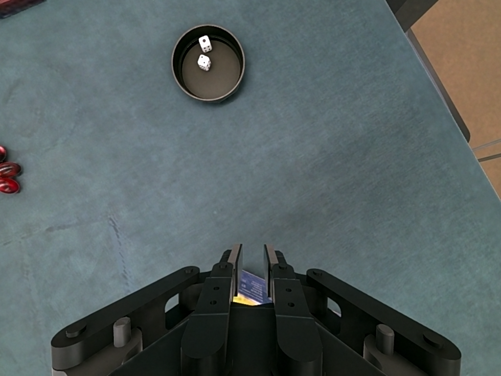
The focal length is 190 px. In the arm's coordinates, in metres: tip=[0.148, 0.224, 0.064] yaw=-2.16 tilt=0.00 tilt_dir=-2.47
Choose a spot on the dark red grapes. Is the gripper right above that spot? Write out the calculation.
Dark red grapes: at (11, 169)
Going straight down, the gripper lands at: (253, 228)
Error right in the image ≈ -0.297 m
Error up in the image ≈ 0.071 m
Image right, in the arm's axes = (cos(yaw), sin(yaw)) = (cos(-2.16), sin(-2.16)) = (-0.556, -0.831)
Image up, in the arm's axes = (-sin(yaw), cos(yaw)) = (0.831, -0.556)
Move = error right * image right + error up * image up = -0.297 * (-0.556, -0.831) + 0.071 * (0.831, -0.556) = (0.224, 0.207) m
Target = tip + move = (0.148, 0.224) + (0.224, 0.207) = (0.372, 0.431) m
Distance to move = sqrt(0.224^2 + 0.207^2) = 0.305 m
Lined up (within 0.02 m)? 0.305 >= 0.02, so no
